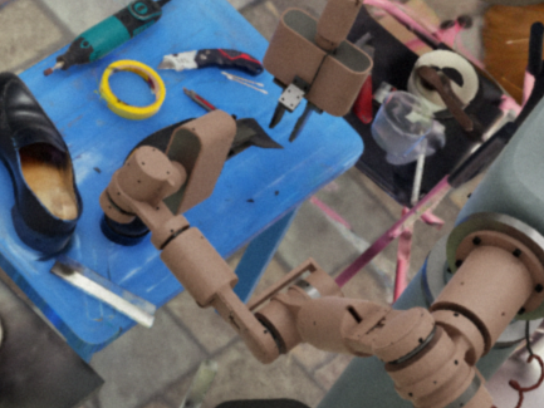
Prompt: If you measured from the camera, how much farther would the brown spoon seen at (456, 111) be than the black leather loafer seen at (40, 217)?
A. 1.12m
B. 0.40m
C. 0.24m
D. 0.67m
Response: D

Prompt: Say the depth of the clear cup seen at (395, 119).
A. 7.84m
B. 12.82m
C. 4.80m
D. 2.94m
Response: C

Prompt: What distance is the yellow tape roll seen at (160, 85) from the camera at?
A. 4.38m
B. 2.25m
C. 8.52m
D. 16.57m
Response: A

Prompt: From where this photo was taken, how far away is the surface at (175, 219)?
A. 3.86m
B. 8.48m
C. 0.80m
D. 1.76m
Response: A

